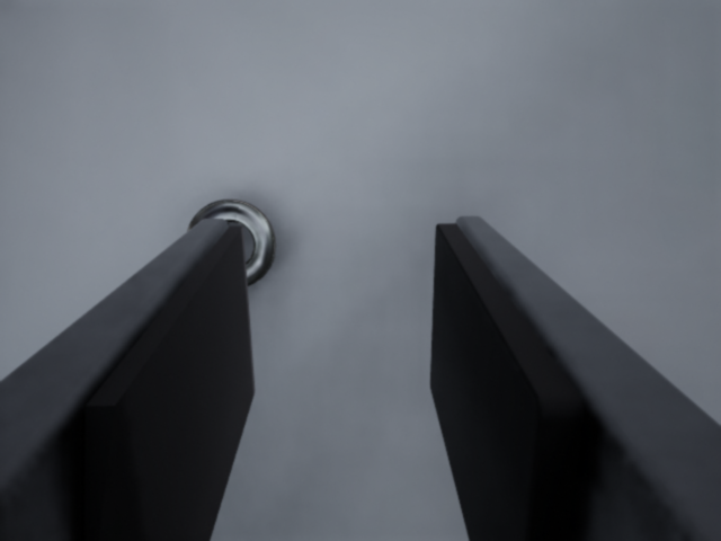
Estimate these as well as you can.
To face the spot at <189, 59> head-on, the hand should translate 1.3 in to the left and 1.5 in up.
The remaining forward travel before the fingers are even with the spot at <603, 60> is 2.0 in.
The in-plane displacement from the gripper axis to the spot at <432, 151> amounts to 0.8 in to the right and 0.7 in up.
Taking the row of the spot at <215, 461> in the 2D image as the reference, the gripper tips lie above it.
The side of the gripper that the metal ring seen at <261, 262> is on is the left.
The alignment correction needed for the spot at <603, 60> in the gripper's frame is 2.3 in to the right and 1.5 in up.
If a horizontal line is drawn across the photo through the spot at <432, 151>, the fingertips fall below it.
